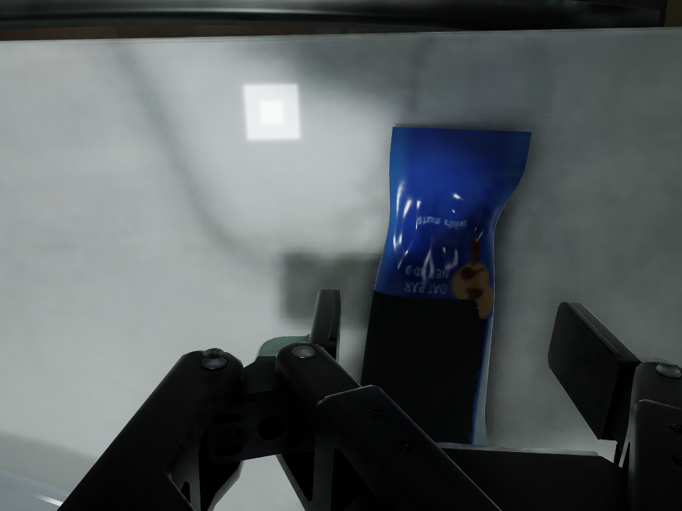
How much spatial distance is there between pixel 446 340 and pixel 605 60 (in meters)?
0.103

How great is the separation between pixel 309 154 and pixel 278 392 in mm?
90

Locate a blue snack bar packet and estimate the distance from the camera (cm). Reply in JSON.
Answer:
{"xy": [437, 238], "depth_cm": 17.2}

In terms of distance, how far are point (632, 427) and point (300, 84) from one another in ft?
0.428

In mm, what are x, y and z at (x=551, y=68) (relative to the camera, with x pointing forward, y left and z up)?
(165, -66, 59)

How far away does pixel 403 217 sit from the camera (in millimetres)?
171

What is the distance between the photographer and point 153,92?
0.556 ft

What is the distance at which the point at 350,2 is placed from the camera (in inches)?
10.06

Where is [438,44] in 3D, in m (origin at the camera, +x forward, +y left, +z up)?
(0.163, -0.031, 0.066)

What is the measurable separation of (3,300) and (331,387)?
0.152 m

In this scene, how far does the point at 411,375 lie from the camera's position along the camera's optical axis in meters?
0.185

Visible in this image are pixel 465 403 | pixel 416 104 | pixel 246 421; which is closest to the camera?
pixel 246 421

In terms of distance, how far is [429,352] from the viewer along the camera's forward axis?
182mm

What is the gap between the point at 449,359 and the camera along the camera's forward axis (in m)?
0.183

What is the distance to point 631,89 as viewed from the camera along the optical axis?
166 millimetres

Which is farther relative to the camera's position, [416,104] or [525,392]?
[525,392]

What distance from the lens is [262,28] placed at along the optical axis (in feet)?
3.308

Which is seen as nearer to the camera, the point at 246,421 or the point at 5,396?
the point at 246,421
